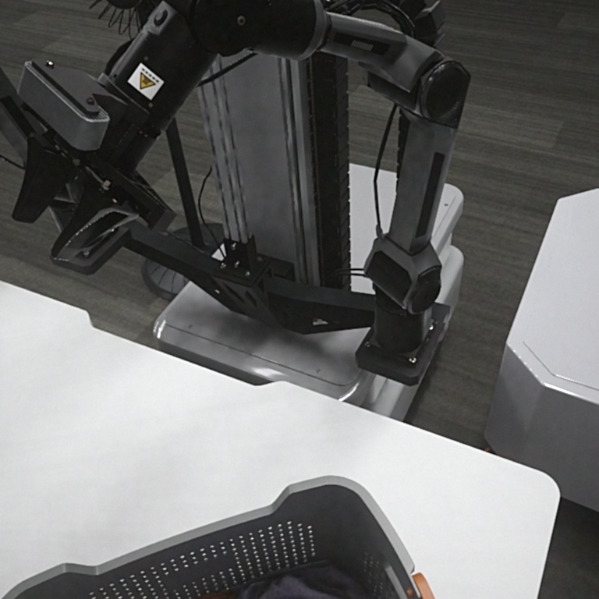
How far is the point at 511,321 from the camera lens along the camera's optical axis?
6.622 ft

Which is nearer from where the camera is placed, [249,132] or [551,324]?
[249,132]

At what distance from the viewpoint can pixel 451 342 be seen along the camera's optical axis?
1.973 metres

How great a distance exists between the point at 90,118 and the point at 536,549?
0.681 meters

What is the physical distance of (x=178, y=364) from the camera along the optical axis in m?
1.004

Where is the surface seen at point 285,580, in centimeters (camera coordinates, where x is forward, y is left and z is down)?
(67.9, 1.5, 29.9)

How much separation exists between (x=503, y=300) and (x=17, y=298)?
1.506 m

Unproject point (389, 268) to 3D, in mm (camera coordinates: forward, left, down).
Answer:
(841, -119, -41)

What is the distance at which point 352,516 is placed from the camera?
649 mm

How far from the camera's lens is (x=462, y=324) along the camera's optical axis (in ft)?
6.646

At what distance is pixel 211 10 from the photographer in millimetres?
462

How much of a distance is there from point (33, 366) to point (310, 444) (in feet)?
1.546

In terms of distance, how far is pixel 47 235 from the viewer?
8.243 feet

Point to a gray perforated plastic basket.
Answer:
[364,537]

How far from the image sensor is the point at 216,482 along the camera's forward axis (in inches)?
33.51

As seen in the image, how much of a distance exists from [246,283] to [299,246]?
0.136 meters

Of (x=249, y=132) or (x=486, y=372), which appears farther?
(x=486, y=372)

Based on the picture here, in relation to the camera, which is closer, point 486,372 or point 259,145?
point 259,145
